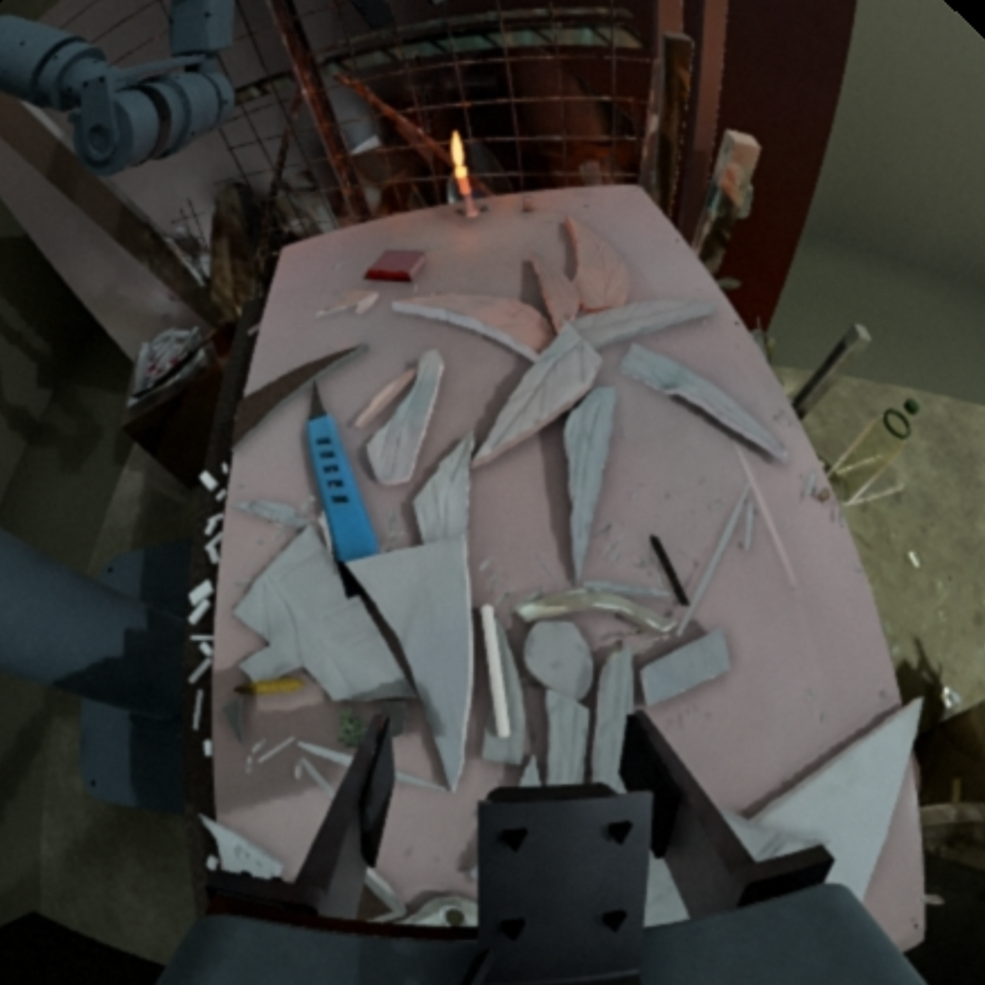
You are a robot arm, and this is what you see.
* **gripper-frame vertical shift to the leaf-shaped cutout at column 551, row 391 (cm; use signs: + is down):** -15.7
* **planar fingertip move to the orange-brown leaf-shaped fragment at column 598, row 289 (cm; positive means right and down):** (+10.0, -26.7)
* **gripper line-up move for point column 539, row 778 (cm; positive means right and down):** (+2.4, +7.1)
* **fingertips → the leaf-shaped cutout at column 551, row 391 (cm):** 26.1
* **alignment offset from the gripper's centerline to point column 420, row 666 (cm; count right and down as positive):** (-4.5, +1.3)
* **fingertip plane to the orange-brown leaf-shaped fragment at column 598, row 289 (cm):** 28.2
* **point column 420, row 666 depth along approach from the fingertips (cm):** 10.9
